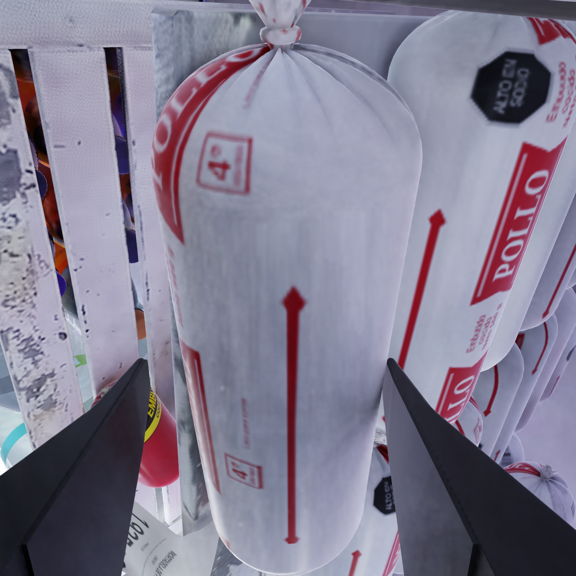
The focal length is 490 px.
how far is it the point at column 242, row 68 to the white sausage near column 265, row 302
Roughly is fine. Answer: about 5 centimeters
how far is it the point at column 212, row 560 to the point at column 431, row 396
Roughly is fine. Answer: about 13 centimeters
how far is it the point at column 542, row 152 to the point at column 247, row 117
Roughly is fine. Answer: about 11 centimeters
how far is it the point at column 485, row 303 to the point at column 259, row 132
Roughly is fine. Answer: about 13 centimeters
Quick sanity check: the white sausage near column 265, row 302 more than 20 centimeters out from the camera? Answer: no
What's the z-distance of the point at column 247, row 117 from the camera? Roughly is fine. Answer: about 9 centimeters
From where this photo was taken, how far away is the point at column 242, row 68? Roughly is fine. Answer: about 10 centimeters
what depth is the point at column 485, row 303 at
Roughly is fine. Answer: about 18 centimeters
